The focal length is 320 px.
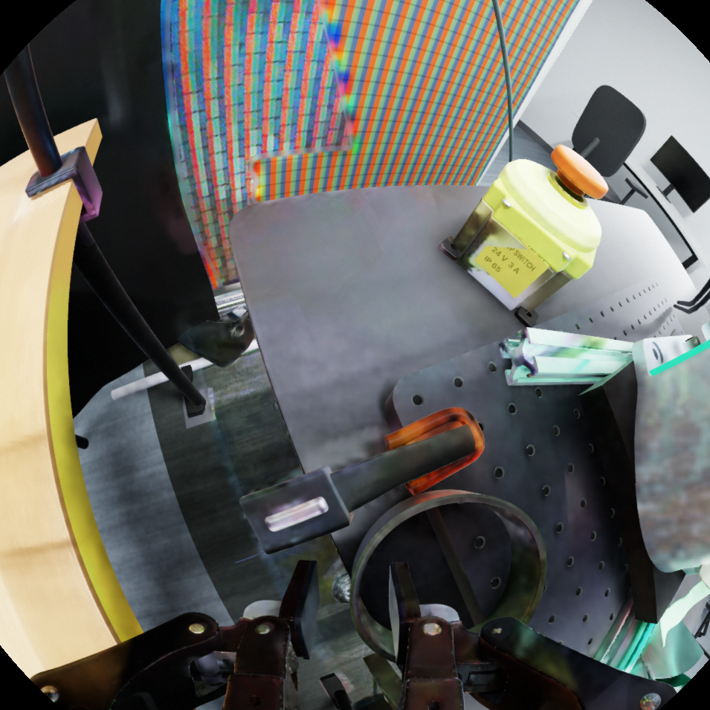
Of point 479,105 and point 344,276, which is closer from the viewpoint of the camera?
point 344,276

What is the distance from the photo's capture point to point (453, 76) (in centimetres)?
54.5

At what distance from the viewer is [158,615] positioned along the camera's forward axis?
1.990 feet

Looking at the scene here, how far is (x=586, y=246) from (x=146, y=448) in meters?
1.107

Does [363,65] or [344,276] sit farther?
[363,65]

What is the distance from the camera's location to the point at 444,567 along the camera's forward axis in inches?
4.90

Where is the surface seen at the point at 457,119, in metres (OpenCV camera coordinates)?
(0.282, -0.661, 0.682)

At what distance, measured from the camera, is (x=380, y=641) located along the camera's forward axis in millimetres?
91

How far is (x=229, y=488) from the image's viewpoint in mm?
841

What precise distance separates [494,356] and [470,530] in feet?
0.303

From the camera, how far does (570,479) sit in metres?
0.143

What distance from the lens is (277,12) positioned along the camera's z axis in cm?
30.5

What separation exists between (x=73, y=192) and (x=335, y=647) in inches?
46.44

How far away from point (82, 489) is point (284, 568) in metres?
0.878

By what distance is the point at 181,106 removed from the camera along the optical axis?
0.403m

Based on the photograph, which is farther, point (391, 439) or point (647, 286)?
point (647, 286)

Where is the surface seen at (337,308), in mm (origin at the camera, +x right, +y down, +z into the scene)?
(-9, -25, 169)
